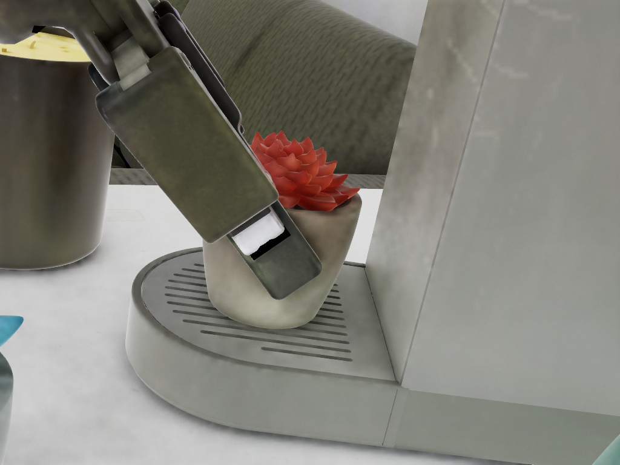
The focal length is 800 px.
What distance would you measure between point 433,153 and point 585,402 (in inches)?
4.23

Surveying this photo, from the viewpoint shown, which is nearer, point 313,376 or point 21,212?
point 313,376

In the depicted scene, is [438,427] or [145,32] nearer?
[145,32]

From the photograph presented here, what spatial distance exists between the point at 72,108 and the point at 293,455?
180 millimetres

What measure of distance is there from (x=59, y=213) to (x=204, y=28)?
2.519 feet

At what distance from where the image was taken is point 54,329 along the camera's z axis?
1.106 ft

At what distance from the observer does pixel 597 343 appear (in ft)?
0.939

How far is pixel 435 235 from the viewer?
10.76 inches

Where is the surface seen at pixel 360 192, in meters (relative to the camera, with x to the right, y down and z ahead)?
(0.037, -0.029, 0.589)

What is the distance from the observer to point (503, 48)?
24.4 centimetres

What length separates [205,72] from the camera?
0.863 ft

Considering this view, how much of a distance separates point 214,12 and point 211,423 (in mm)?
881

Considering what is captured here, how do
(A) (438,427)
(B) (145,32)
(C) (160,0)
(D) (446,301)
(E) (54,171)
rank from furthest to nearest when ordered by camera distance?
(E) (54,171) > (C) (160,0) > (A) (438,427) > (D) (446,301) > (B) (145,32)

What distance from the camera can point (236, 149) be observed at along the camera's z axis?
0.768 ft

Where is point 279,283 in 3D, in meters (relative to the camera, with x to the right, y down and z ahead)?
(-0.011, 0.018, 0.289)

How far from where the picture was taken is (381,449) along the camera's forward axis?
11.90 inches

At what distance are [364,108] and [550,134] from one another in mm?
556

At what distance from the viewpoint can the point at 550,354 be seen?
287 mm

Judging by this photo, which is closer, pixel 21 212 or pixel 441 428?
pixel 441 428

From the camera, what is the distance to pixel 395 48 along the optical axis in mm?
801

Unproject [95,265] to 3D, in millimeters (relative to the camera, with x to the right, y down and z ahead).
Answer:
(-107, 16, 399)

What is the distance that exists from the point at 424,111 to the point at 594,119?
0.078 metres

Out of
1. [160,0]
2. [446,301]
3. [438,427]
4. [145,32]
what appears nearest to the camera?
[145,32]
